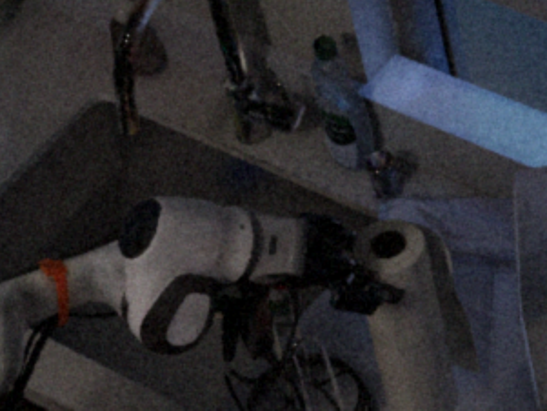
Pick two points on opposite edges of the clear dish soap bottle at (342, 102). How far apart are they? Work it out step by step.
Physical size ≈ 6.4 cm
Edge pixels: (318, 109), (361, 98)
Size in pixels = √((361 − 318)² + (109 − 98)²) = 44 px
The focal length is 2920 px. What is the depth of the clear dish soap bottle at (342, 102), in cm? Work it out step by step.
Depth = focal length × physical size / size in pixels = 2920 × 6.4 / 44 = 424.7 cm
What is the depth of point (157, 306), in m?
3.233
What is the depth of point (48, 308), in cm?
330.5
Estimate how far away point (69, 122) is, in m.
4.336
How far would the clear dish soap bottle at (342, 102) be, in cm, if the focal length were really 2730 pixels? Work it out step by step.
Depth = focal length × physical size / size in pixels = 2730 × 6.4 / 44 = 397.1 cm
